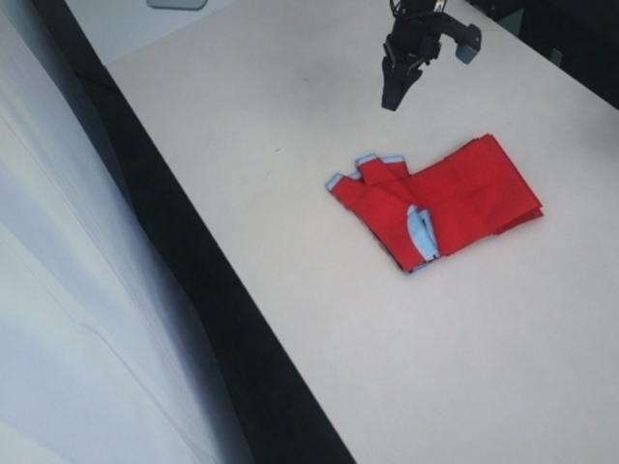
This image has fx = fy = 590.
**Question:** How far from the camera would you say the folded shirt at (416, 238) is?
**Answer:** Approx. 90.7 centimeters

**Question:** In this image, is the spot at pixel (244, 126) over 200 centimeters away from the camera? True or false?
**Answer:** False

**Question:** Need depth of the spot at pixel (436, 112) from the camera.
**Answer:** Approx. 107.0 centimeters

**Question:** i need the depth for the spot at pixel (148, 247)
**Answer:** Approx. 125.6 centimeters

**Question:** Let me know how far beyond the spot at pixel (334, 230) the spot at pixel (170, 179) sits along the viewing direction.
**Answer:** Approx. 110.8 centimeters

